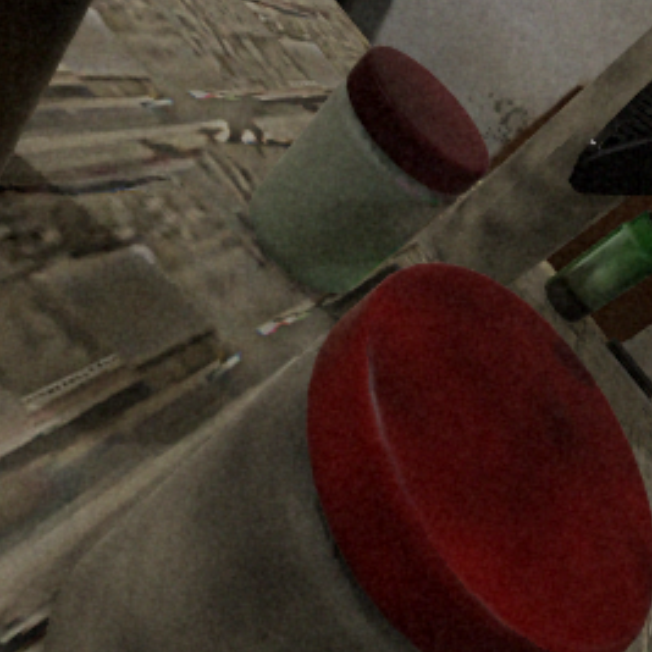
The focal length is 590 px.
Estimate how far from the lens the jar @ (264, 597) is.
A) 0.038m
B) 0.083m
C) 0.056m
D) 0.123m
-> D
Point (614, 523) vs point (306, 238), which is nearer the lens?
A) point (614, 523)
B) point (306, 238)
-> A
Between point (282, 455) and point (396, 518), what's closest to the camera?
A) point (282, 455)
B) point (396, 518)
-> B
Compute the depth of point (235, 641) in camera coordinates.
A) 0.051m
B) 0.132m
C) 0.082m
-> B
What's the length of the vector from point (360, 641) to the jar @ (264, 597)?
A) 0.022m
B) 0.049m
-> A
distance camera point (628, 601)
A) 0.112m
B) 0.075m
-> A
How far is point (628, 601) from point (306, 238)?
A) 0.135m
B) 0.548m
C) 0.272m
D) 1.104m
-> C
